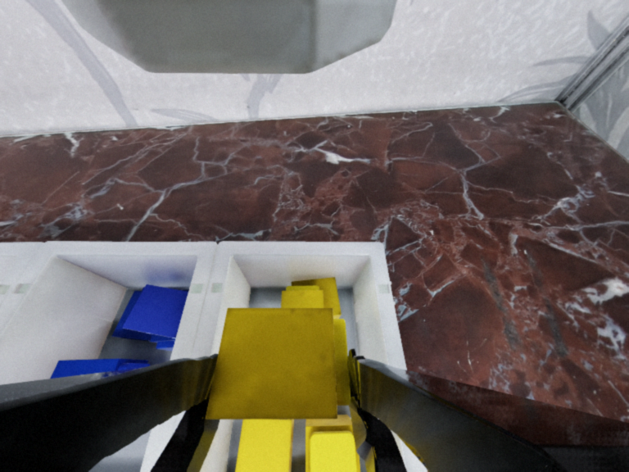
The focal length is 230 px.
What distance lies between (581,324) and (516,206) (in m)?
0.14

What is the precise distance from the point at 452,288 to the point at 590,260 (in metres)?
0.17

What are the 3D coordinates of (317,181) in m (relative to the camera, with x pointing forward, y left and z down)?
(0.302, -0.004, -0.073)

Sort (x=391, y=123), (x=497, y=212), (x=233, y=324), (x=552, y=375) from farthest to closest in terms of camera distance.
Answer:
1. (x=391, y=123)
2. (x=497, y=212)
3. (x=552, y=375)
4. (x=233, y=324)

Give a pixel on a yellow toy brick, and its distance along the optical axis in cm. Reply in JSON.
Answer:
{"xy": [253, 369], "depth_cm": 7.2}

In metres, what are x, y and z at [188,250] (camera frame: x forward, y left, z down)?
(0.158, 0.088, 0.010)

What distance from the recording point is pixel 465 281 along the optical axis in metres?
0.23

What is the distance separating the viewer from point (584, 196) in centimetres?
29.8

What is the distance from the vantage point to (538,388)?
18.8cm

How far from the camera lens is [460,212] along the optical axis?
0.920 ft

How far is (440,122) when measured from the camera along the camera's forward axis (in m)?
0.37

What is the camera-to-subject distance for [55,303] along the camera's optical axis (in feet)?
0.51

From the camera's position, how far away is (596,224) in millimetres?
275

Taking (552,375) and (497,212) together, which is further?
(497,212)

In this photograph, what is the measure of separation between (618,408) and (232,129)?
51.2 cm

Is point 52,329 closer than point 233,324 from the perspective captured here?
No

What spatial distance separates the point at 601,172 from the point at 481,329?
1.080 ft

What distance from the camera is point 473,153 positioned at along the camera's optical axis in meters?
0.34
